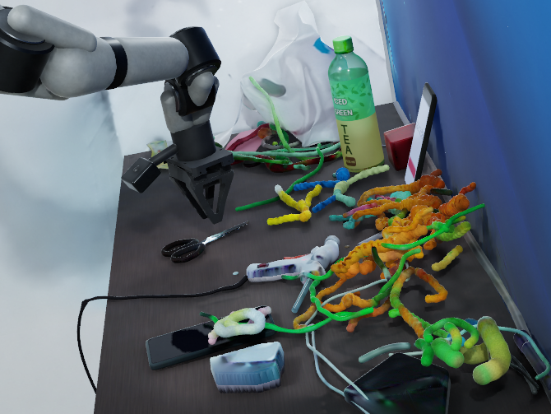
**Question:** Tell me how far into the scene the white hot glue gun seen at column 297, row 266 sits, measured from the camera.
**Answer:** The camera is 1.70 m from the white hot glue gun seen at column 297, row 266.

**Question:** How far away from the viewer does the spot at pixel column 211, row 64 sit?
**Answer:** It's 1.69 m away.

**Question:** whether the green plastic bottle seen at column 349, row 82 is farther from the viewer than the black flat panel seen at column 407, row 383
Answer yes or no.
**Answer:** yes

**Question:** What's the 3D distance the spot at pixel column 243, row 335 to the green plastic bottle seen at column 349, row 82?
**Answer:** approx 0.55 m

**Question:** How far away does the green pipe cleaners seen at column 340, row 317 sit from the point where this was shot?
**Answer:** Estimated at 1.52 m.

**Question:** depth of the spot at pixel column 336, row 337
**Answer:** It's about 1.54 m away.

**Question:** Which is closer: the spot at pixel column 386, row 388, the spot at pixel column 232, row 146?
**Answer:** It looks like the spot at pixel column 386, row 388 is nearer.

